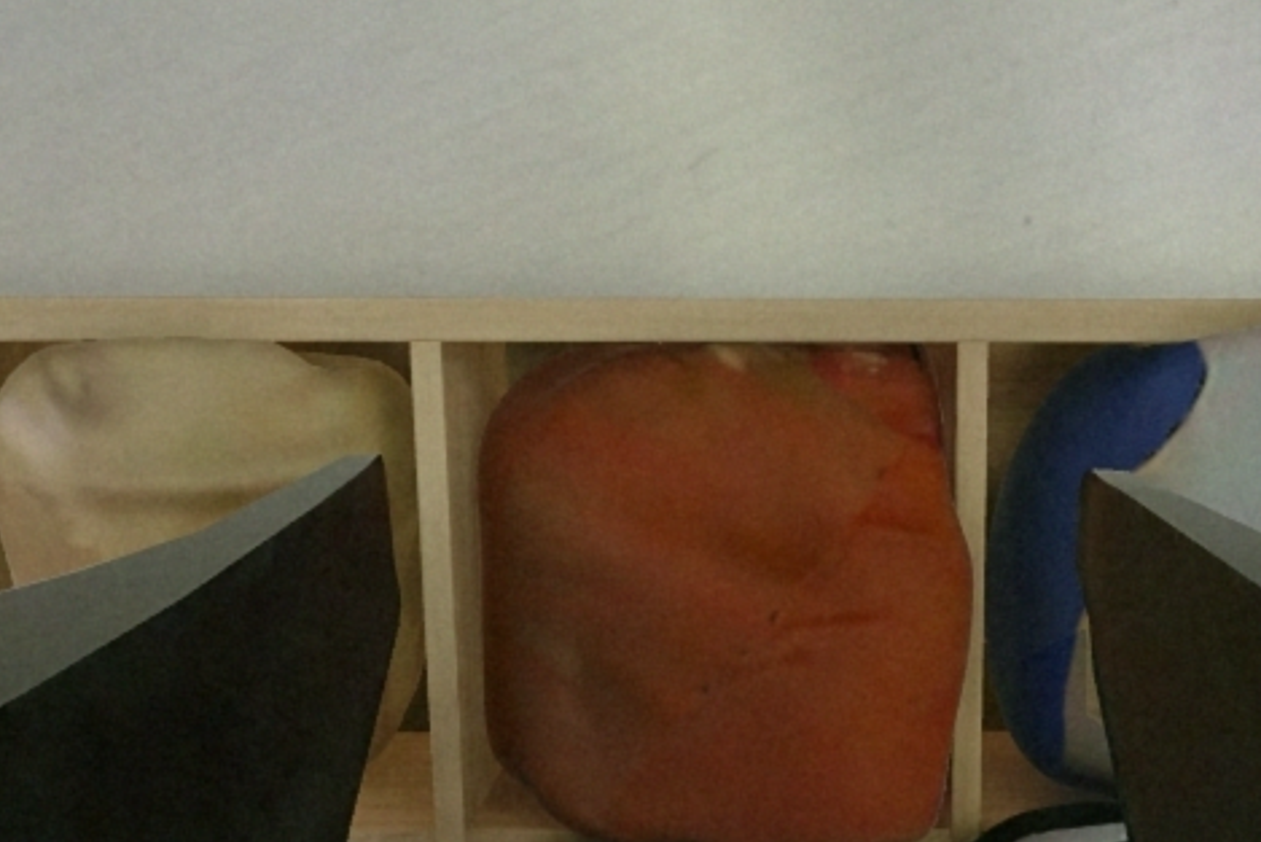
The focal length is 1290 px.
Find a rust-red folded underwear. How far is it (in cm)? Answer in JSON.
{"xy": [783, 550], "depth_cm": 17.7}
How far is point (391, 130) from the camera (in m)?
0.221
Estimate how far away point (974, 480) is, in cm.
18.1
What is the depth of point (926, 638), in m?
0.173
